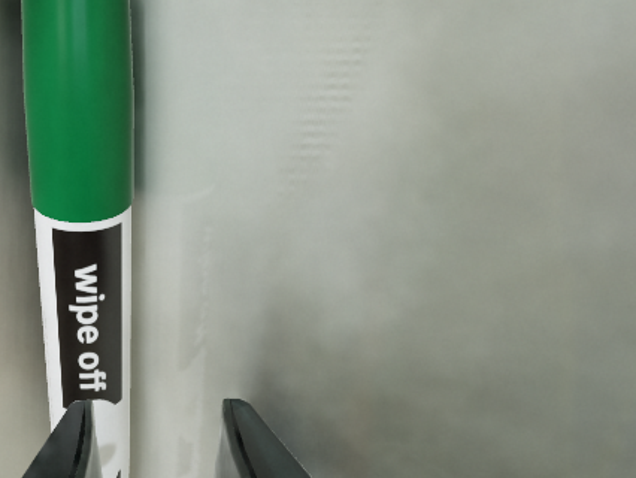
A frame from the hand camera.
Of pixel (123, 375) and pixel (79, 185), which one is farther from the camera?

pixel (123, 375)

Check whether pixel (76, 262) lies at a greater depth than pixel (451, 435).

yes

Kindly provide the distance between pixel (76, 262) and pixel (79, 185). Answer in centimeters.

approx. 1.4 centimeters

Is pixel (54, 220) out past 6 centimeters from the camera?

yes

How far away from the viewer does pixel (187, 144) sit? Answer in centimeters.

approx. 9.0 centimeters

Roughly how far is pixel (187, 144) from pixel (451, 435) in the actual scene? Answer in centimeters.

approx. 5.3 centimeters

How far from the camera would you say pixel (372, 314) is? Answer in centimeters.

approx. 7.6 centimeters

Roughly how far is pixel (54, 220) from pixel (372, 314) in the actual scene? Answer in centimeters.

approx. 5.3 centimeters

